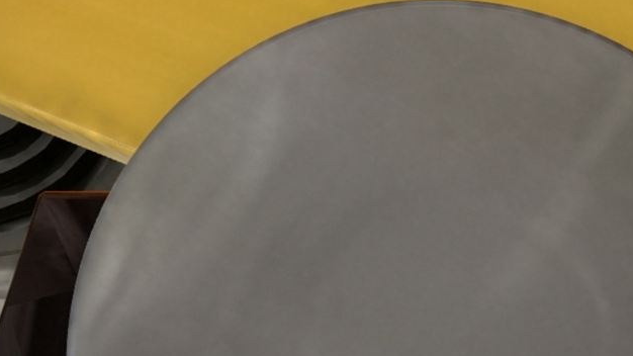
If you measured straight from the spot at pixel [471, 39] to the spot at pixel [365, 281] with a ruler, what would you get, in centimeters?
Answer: 1.7
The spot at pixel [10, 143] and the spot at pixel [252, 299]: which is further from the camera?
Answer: spot at pixel [10, 143]
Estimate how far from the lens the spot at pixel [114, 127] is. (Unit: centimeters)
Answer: 17.9
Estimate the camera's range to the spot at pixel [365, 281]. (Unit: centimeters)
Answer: 7.7
